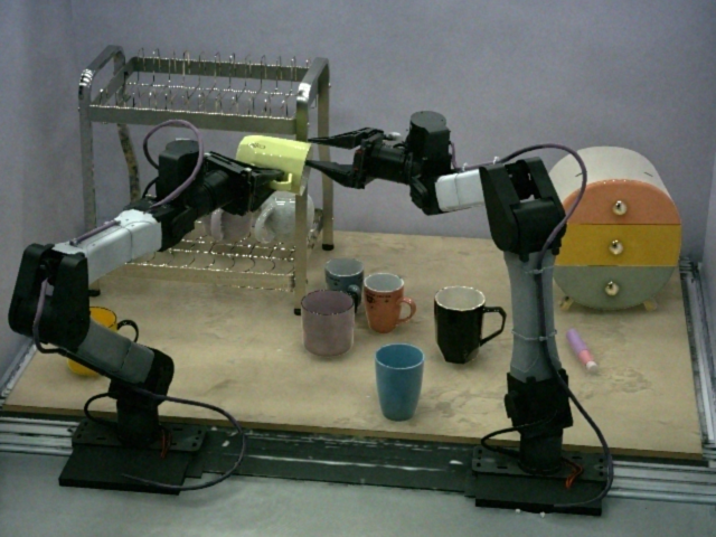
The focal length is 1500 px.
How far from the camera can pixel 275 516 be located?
2.151 meters

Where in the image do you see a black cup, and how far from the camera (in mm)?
(464, 340), 2486 mm

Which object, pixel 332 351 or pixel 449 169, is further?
pixel 332 351

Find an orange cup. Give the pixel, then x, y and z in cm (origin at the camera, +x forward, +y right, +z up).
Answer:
(385, 285), at (263.2, 4.8, -3.0)

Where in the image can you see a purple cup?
(320, 321)

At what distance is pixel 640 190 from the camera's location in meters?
2.572

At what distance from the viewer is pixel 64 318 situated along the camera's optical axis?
78.56 inches

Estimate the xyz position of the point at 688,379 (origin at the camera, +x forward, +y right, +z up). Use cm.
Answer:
(248.3, 54.6, -18.4)

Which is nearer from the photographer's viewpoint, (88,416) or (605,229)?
(88,416)

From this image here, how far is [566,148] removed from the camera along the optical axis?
2.095 metres

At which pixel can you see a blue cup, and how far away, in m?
(406, 376), 2.316 m

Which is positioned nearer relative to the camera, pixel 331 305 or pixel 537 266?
pixel 537 266

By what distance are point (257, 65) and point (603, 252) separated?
0.712 metres

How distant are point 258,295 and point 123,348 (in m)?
0.596

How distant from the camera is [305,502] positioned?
2.180m

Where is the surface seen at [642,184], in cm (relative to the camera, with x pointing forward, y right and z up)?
(256.9, 48.6, 14.4)

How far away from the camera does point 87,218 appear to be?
2.671 m

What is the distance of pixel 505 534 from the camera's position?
83.27 inches

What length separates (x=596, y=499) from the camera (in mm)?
2160

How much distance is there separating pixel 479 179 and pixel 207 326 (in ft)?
2.207

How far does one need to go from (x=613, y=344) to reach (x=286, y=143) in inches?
26.37
